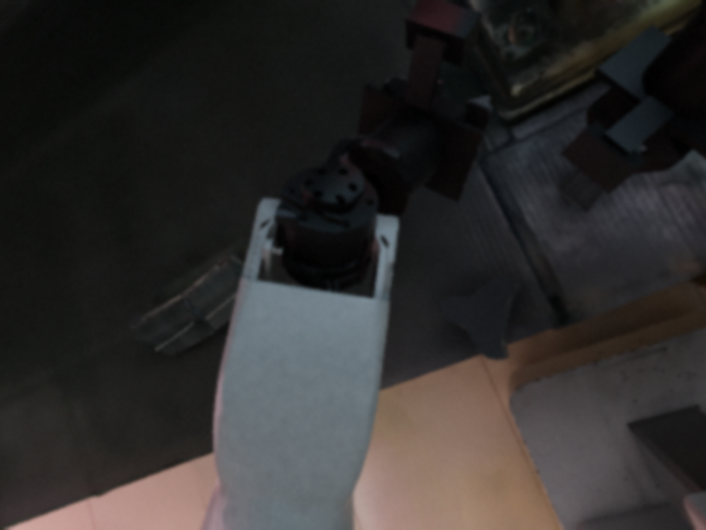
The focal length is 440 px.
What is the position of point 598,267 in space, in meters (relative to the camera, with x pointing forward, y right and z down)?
(0.480, 0.252, 0.003)

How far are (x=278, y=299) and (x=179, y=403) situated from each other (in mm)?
449

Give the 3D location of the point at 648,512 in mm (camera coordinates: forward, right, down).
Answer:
(860, 539, 455)

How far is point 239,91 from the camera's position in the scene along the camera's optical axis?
24.11 inches

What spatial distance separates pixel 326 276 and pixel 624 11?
0.385 m

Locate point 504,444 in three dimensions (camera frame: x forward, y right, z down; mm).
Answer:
(1193, 392, 468)

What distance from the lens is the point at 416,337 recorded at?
52.4 cm

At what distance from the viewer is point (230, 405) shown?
24.1cm

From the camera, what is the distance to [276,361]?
0.246 metres

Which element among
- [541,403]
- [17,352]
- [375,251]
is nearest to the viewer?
[375,251]

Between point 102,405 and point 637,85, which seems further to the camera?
point 102,405

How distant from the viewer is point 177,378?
0.618 meters

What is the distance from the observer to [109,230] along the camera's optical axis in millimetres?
669

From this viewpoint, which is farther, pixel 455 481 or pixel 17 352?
pixel 455 481

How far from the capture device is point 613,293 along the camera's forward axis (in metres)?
0.475

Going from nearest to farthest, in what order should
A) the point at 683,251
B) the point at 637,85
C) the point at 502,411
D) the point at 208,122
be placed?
the point at 637,85 < the point at 683,251 < the point at 208,122 < the point at 502,411

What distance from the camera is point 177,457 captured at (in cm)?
61.1

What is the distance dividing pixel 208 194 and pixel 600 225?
48.5 centimetres

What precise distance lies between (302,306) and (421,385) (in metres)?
1.077

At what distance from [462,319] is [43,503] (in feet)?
2.376

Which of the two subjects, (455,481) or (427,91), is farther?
(455,481)

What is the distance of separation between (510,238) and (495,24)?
0.705ft

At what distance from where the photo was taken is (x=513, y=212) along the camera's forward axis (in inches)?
19.78
